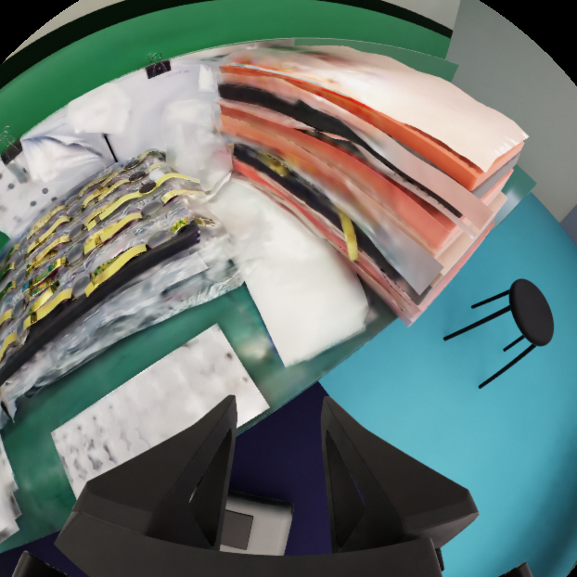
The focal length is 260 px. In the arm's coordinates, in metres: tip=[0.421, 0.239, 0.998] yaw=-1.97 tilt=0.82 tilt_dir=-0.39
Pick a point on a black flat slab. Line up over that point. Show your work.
Black flat slab: at (318, 113)
Where the gripper would land: (280, 426)
Gap right in the image ≈ 0.043 m
Gap up in the image ≈ 0.336 m
Image right, in the arm's axes = (cos(yaw), sin(yaw)) = (cos(-1.97), sin(-1.97)) = (-0.389, -0.921)
Image up, in the arm's axes = (-sin(yaw), cos(yaw)) = (0.921, -0.389)
Move = gap right × image right + gap up × image up = 0.043 × (-0.389, -0.921) + 0.336 × (0.921, -0.389) = (0.293, -0.170) m
New position = tip + move = (0.421, 0.239) + (0.293, -0.170) = (0.714, 0.069) m
Distance to move = √(0.293² + (-0.170)²) = 0.339 m
Lined up before moving (within 0.02 m)? 0.339 ≥ 0.02, so no
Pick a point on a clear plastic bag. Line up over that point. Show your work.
Clear plastic bag: at (85, 339)
Where the gripper would land: (280, 426)
Gap right in the image ≈ -0.306 m
Gap up in the image ≈ 0.091 m
Image right, in the arm's axes = (cos(yaw), sin(yaw)) = (cos(-1.97), sin(-1.97)) = (-0.389, -0.921)
Image up, in the arm's axes = (-sin(yaw), cos(yaw)) = (0.921, -0.389)
Move = gap right × image right + gap up × image up = -0.306 × (-0.389, -0.921) + 0.091 × (0.921, -0.389) = (0.203, 0.246) m
New position = tip + move = (0.421, 0.239) + (0.203, 0.246) = (0.624, 0.485) m
Distance to move = √(0.203² + 0.246²) = 0.319 m
Lined up before moving (within 0.02 m)? 0.319 ≥ 0.02, so no
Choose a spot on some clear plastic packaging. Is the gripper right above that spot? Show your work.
Clear plastic packaging: at (119, 243)
Where the gripper would land: (280, 426)
Gap right in the image ≈ -0.260 m
Gap up in the image ≈ 0.239 m
Image right, in the arm's axes = (cos(yaw), sin(yaw)) = (cos(-1.97), sin(-1.97)) = (-0.389, -0.921)
Image up, in the arm's axes = (-sin(yaw), cos(yaw)) = (0.921, -0.389)
Move = gap right × image right + gap up × image up = -0.260 × (-0.389, -0.921) + 0.239 × (0.921, -0.389) = (0.321, 0.146) m
New position = tip + move = (0.421, 0.239) + (0.321, 0.146) = (0.742, 0.385) m
Distance to move = √(0.321² + 0.146²) = 0.353 m
Lined up (within 0.02 m)? 0.353 ≥ 0.02, so no
